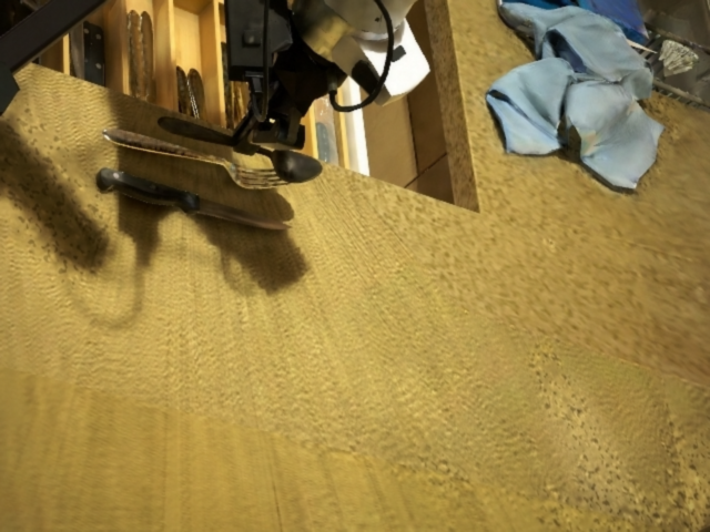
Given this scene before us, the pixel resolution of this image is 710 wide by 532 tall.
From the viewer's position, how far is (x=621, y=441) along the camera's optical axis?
2175 mm

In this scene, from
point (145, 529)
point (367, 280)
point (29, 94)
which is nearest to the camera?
point (145, 529)

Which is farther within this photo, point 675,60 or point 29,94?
point 675,60

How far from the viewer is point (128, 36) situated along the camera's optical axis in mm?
2206

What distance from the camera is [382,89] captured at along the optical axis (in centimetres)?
178.7

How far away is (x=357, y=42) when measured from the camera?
1.77m

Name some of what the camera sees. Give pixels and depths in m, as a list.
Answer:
- steak knife (180, 197): 1.937 m
- light blue cloth (564, 45): 2.430 m
- fork (127, 139): 1.940 m
- table knife (140, 73): 2.193 m
- knives (149, 42): 2.224 m
- utensil (308, 170): 1.992 m

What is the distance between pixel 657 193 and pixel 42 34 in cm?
109.9

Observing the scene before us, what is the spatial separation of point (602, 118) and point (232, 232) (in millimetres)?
558

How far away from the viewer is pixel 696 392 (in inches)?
90.32

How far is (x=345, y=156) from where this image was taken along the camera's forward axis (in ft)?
7.51

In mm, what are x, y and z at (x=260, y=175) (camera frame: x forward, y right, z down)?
(2025, -92, -87)

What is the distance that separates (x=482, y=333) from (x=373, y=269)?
13.9 cm

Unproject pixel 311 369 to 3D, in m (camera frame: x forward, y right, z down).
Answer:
(1.949, -0.041, 0.096)

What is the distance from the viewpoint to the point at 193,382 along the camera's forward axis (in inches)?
72.88

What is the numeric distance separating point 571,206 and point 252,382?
568 mm

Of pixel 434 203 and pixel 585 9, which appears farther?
pixel 585 9

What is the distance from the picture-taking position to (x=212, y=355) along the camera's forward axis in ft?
6.17
